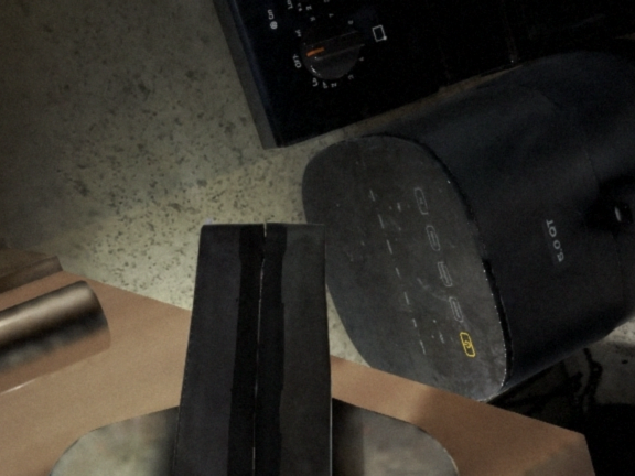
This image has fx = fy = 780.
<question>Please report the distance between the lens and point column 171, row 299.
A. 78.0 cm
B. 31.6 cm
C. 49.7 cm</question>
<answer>A. 78.0 cm</answer>
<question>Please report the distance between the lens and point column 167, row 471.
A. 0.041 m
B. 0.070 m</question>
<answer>B. 0.070 m</answer>
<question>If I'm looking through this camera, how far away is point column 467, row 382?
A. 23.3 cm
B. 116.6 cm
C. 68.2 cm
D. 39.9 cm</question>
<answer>C. 68.2 cm</answer>
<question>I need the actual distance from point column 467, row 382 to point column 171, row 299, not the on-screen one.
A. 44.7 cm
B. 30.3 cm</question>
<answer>B. 30.3 cm</answer>
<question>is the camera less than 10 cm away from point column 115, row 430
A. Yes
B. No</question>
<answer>A. Yes</answer>
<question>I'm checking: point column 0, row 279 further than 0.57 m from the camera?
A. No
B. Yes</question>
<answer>A. No</answer>
